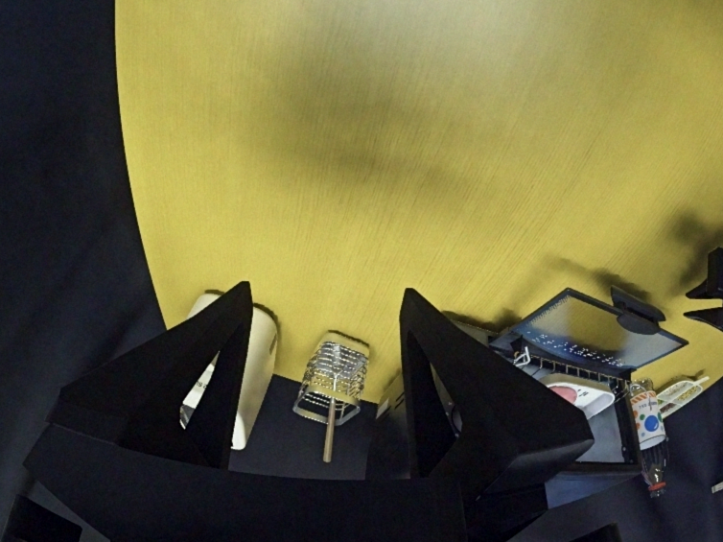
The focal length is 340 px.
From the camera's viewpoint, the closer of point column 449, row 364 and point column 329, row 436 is point column 449, row 364.
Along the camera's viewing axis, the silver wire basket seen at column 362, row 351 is 478 millimetres out.
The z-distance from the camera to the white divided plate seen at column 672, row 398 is 487 millimetres.
